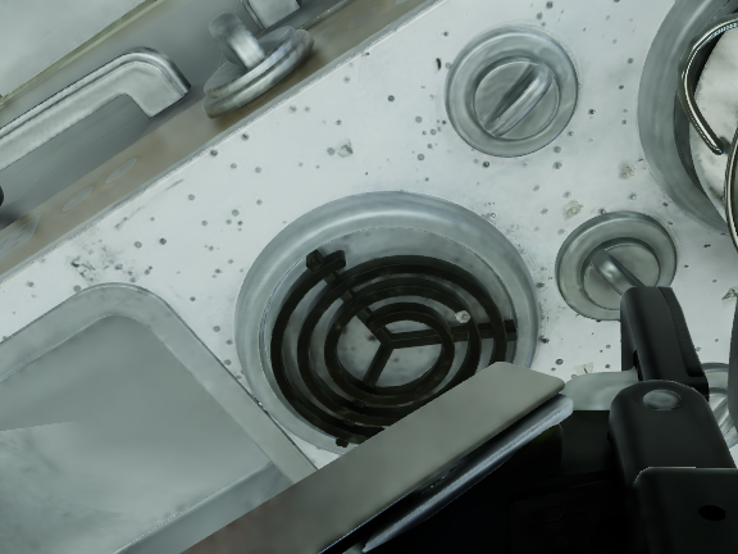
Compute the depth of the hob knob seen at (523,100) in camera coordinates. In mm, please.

Depth: 395 millimeters.

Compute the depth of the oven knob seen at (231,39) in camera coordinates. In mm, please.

Depth: 438 millimeters.

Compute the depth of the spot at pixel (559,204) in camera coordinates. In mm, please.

Depth: 440 millimeters.

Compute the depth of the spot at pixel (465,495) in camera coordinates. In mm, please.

Depth: 108 millimeters.

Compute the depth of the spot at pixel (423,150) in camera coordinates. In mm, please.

Depth: 426 millimeters.

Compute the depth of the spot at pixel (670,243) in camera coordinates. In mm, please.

Depth: 446 millimeters.

